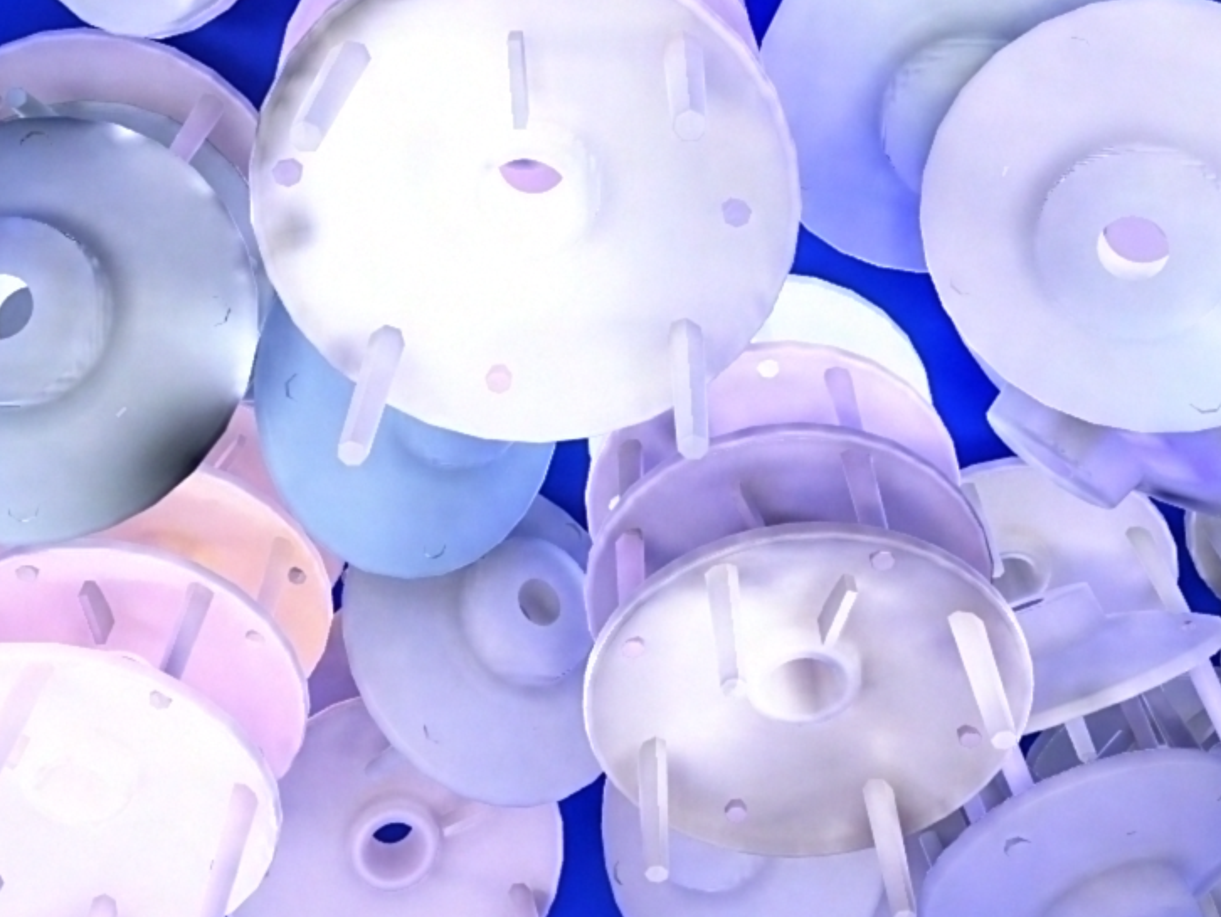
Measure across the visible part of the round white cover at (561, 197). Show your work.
Actual size ≈ 8.5 cm
Edges: (250, 204), (800, 193)
Size in the image = √((800 - 250)² + (204 - 193)²) = 550 px
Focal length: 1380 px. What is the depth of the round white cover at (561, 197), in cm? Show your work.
Depth = focal length · actual size / size in the image = 1380 · 8.5 / 550 = 21.3 cm
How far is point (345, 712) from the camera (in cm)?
33.9
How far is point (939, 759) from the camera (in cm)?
27.5
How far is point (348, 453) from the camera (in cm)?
20.1
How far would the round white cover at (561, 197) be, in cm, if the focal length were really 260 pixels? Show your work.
Depth = focal length · actual size / size in the image = 260 · 8.5 / 550 = 4.0 cm
